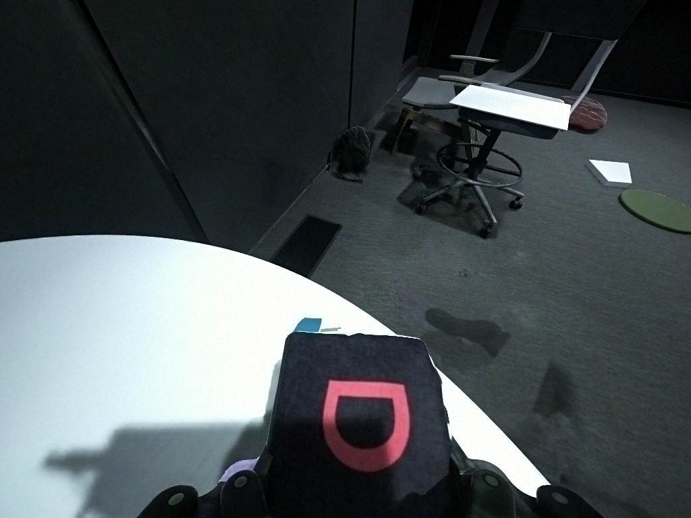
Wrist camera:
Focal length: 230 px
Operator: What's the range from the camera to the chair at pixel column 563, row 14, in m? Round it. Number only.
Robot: 1.0
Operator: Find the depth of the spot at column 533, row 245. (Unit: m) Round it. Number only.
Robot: 1.3
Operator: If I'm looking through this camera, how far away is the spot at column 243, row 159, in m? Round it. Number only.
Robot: 0.9
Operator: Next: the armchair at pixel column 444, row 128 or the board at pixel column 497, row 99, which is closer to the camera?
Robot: board
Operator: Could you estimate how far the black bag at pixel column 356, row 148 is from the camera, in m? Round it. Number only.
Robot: 1.8
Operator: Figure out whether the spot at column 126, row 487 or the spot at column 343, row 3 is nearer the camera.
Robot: spot at column 126, row 487
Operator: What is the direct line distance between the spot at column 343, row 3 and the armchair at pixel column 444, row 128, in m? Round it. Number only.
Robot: 0.9
